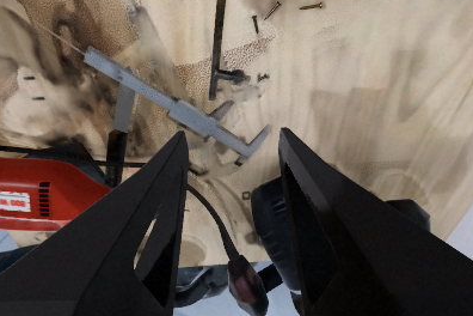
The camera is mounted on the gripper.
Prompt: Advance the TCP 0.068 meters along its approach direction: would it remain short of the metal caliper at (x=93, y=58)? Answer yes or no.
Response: yes

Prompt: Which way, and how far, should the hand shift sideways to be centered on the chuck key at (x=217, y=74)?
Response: left by 0.013 meters

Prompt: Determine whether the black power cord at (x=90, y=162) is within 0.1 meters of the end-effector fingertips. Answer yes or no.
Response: no

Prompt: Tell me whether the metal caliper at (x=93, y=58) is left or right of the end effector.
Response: left

